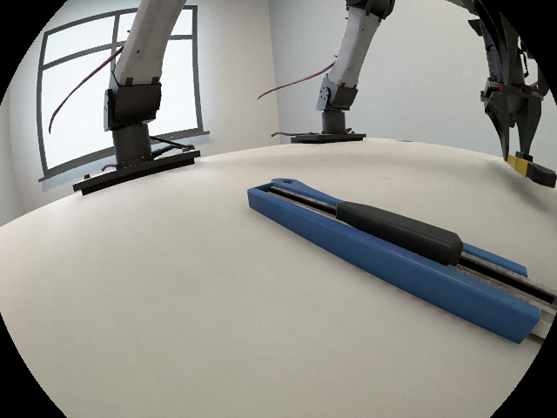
How far off is pixel x=159, y=55 from whoever took this picture?
(A) 176 mm
(B) 356 mm
(C) 721 mm
(D) 1459 mm
Answer: (A)
Please tell me the depth of the blue utility knife at x=474, y=284 as seen from the camera.
Answer: 24 mm
I'd like the distance from the camera to pixel x=459, y=219.
(A) 63 mm
(B) 36 mm
Answer: (A)
Along the viewing direction, how far away is pixel x=300, y=185?
(A) 89 mm
(B) 47 mm
(C) 25 mm
Answer: (A)
What is the depth value of pixel x=383, y=66?
(A) 505 mm
(B) 1081 mm
Answer: (B)
distance camera pixel x=346, y=42
(A) 200 mm
(B) 123 mm
(C) 75 mm
(D) 326 mm
Answer: (D)
Find the distance between pixel x=385, y=37 and the camera.
(A) 955 mm
(B) 1967 mm
(C) 4048 mm
Answer: (A)
